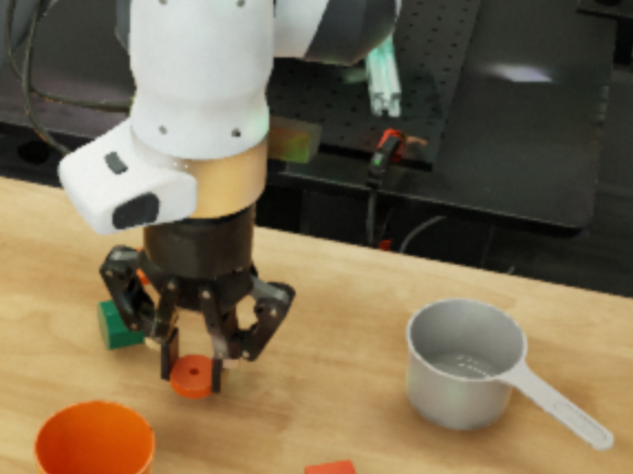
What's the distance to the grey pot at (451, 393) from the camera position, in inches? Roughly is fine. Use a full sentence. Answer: Relative to the camera, the grey pot at (451, 393) sits at a depth of 38 inches.
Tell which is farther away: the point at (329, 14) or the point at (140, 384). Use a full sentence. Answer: Between the point at (329, 14) and the point at (140, 384), the more distant from the lens is the point at (140, 384).
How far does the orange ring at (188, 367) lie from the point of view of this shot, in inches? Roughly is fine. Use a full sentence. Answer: The estimated depth of the orange ring at (188, 367) from the camera is 39 inches.
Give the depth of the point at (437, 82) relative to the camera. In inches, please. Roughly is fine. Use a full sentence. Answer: By my estimate, the point at (437, 82) is 54 inches from the camera.
